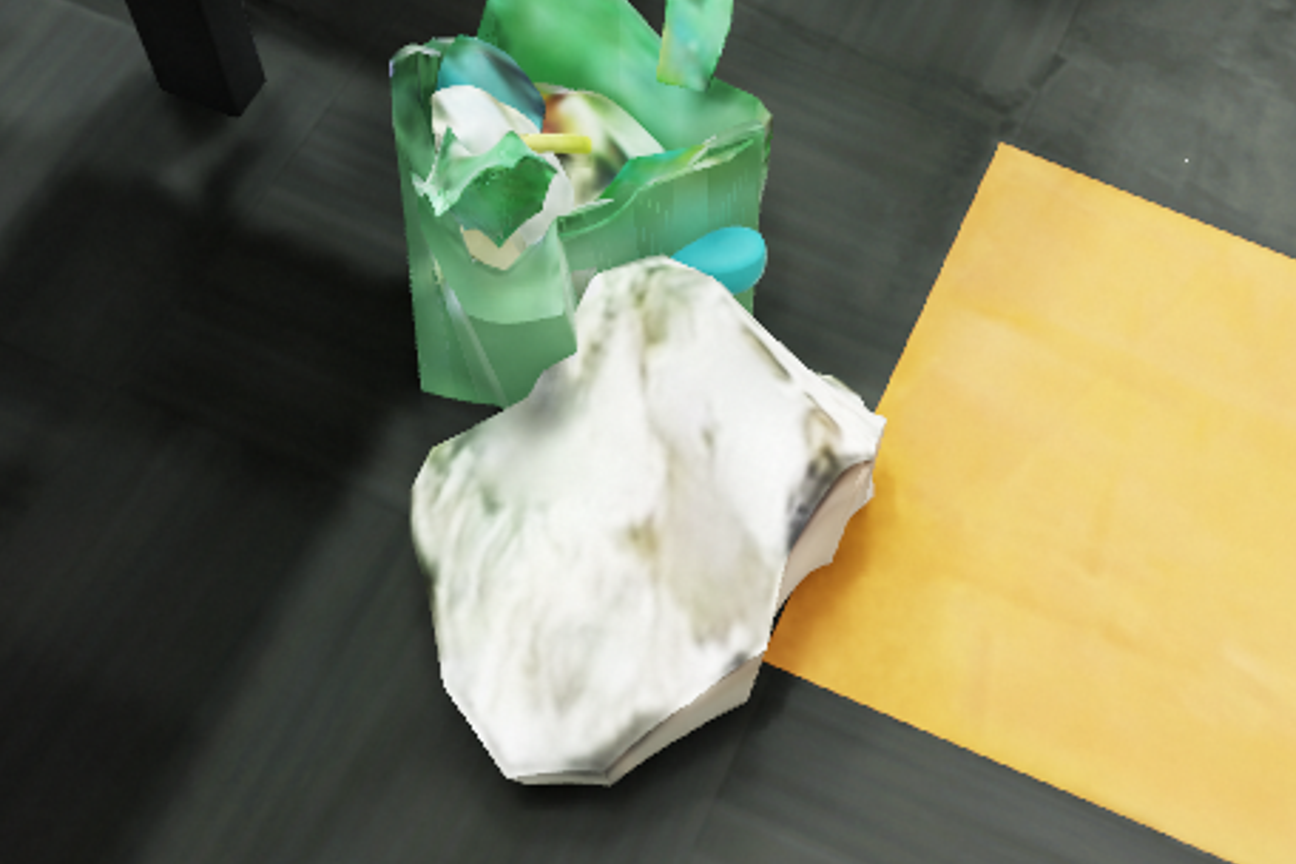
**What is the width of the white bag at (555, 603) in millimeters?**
365 mm

